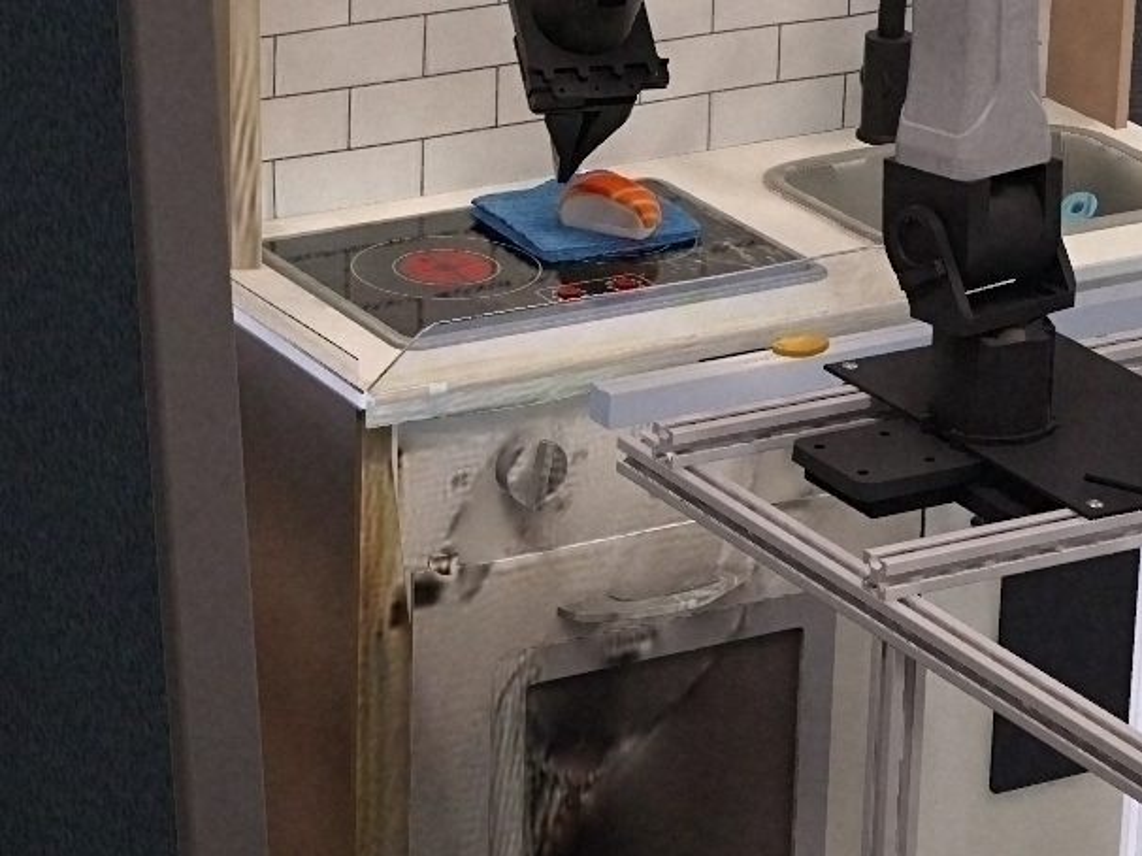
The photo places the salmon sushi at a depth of 9.8 feet.
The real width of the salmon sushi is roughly 0.1 feet.
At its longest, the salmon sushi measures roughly 0.2 feet.
